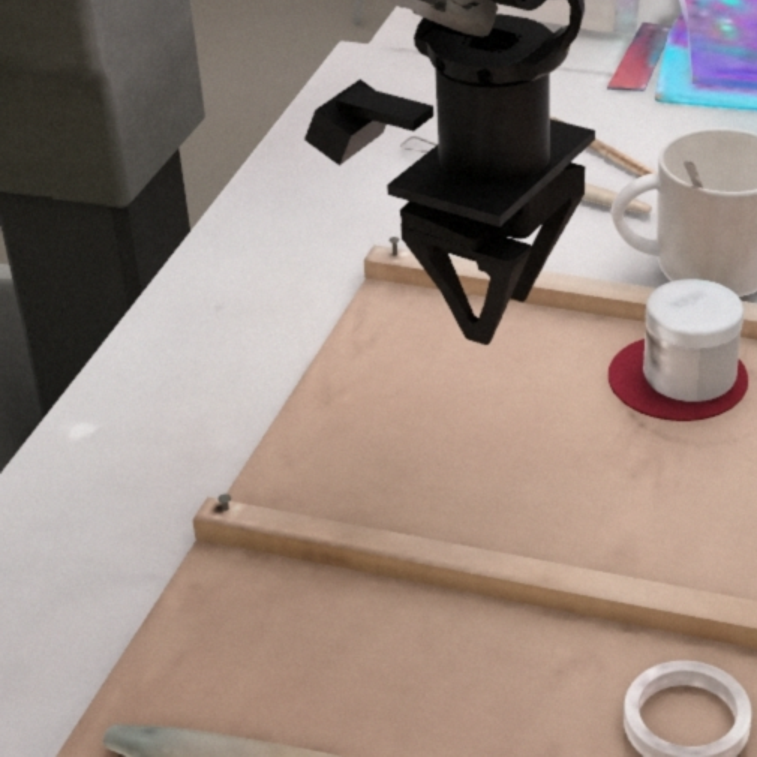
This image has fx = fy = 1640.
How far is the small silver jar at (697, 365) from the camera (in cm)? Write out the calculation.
True span ≈ 5.8 cm
Edges: (644, 361), (737, 368)
Span in the image = √((737 − 644)² + (368 − 361)²) = 93 px
Depth = focal length × true span ÷ span in the image = 1640 × 5.8 ÷ 93 = 102.3 cm
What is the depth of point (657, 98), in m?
1.369
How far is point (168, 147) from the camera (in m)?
1.383
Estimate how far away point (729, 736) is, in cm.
79.8
